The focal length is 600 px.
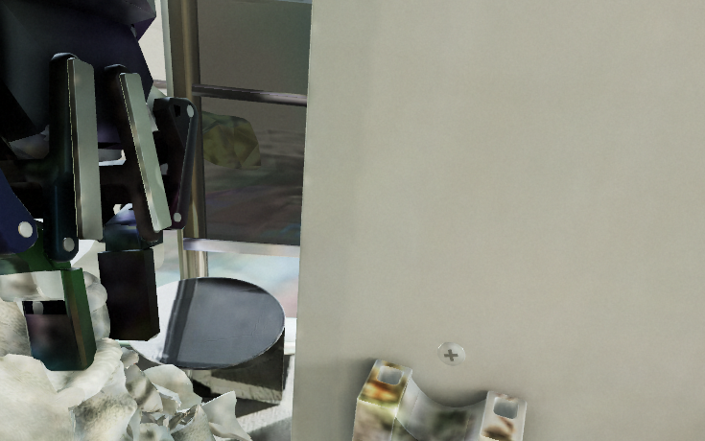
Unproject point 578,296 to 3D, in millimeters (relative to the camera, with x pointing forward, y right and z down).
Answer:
(143, 56, 19)

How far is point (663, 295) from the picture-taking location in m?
0.135

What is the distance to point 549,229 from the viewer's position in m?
0.139

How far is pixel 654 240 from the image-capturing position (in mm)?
131

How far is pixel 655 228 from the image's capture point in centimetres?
13.0

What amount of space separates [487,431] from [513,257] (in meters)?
0.045

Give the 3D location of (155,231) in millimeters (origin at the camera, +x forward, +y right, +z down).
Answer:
(251, -79, 5)

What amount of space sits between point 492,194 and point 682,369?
0.212ft

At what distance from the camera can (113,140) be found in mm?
238

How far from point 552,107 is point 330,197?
0.058 m

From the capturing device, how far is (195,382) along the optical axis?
6.381ft

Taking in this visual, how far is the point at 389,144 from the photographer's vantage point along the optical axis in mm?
144

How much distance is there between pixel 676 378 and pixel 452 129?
83 millimetres

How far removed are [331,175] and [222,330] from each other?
165.3 cm

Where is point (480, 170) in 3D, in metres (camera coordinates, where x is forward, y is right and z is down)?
(0.139, 0.030, -0.011)

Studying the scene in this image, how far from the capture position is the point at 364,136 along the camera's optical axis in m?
0.146

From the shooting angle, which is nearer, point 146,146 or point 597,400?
point 597,400

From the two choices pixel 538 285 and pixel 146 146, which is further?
pixel 146 146

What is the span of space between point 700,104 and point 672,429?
0.084 meters

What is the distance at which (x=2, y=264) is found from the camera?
7.82 inches
